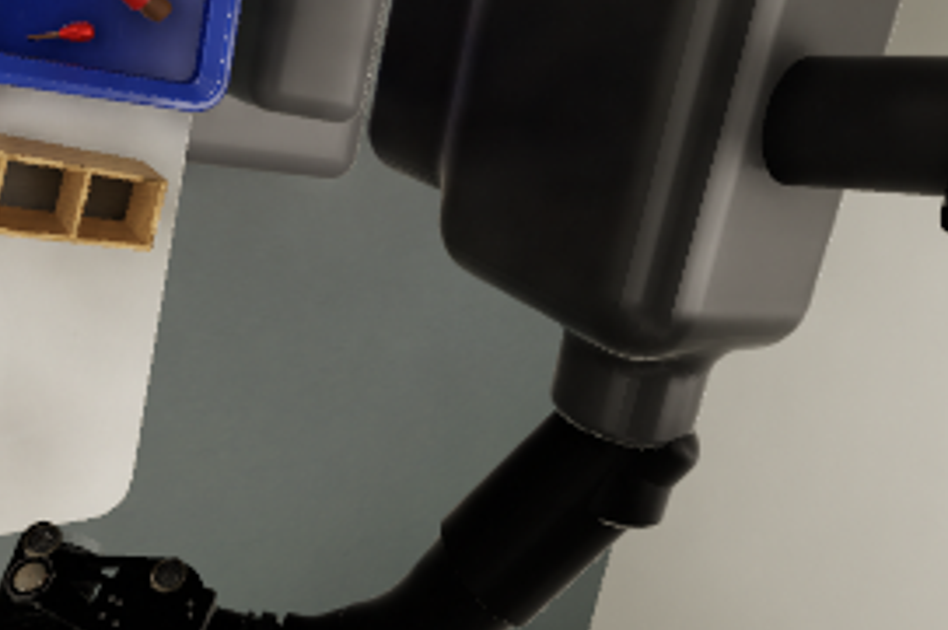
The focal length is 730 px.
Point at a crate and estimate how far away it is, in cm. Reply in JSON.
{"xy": [22, 183], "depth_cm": 62.8}
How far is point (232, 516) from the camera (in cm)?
171.7
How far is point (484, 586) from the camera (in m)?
0.471
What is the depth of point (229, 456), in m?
1.668
